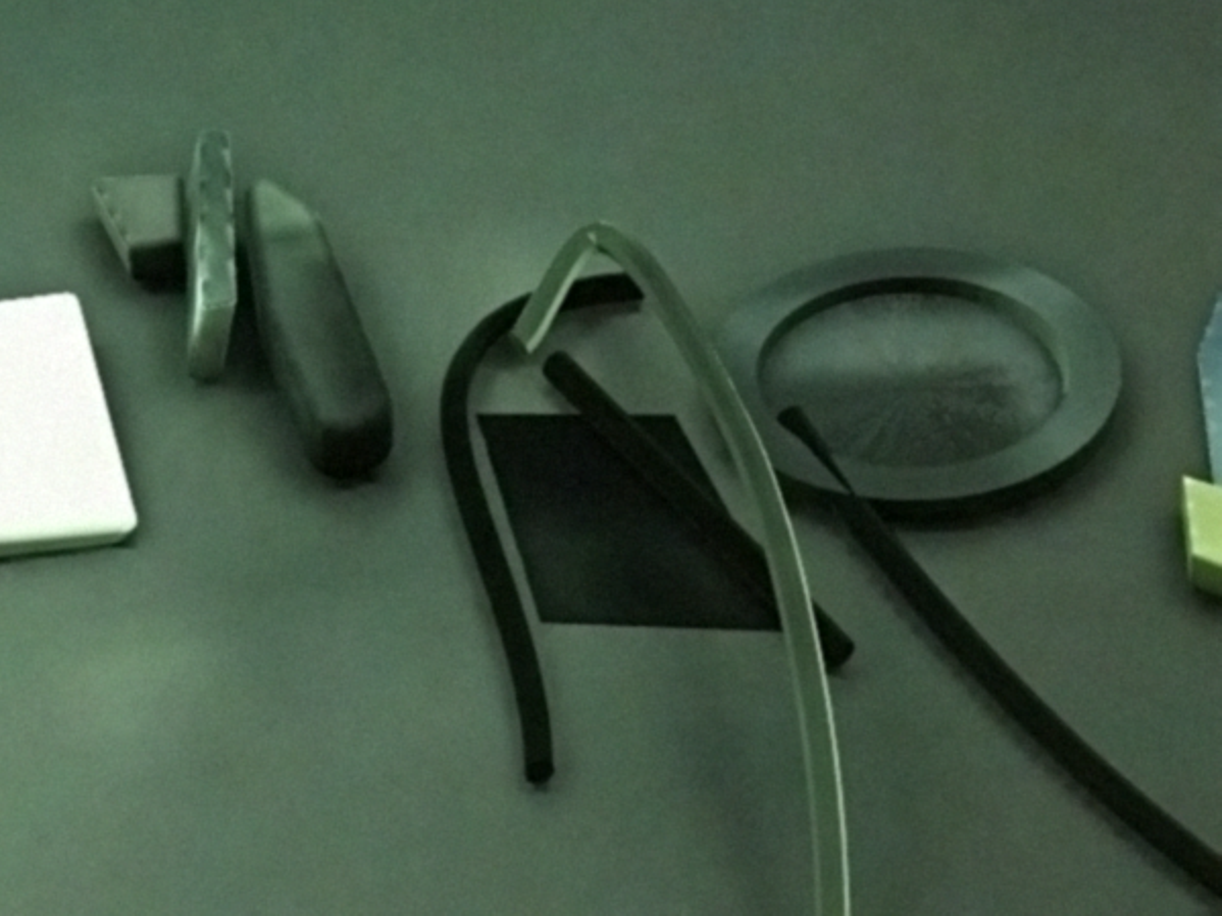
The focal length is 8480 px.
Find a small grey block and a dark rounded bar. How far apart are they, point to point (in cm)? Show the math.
Small grey block: at (135, 221), depth ≈ 178.0 cm
Dark rounded bar: at (347, 419), depth ≈ 172.2 cm
Gap in the image plane ≈ 5.9 cm
Depth gap = 178.0 - 172.2 = 5.8 cm
Total distance = sqrt(gap in the image plane^2 + depth gap^2) = sqrt(5.9^2 + 5.8^2) = 8.3 cm
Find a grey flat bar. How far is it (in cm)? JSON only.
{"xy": [219, 298], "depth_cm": 174.4}
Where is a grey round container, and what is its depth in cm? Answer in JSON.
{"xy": [1008, 366], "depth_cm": 175.0}
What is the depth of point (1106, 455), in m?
1.729
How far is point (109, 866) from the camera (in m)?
1.645
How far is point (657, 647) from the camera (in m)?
1.688
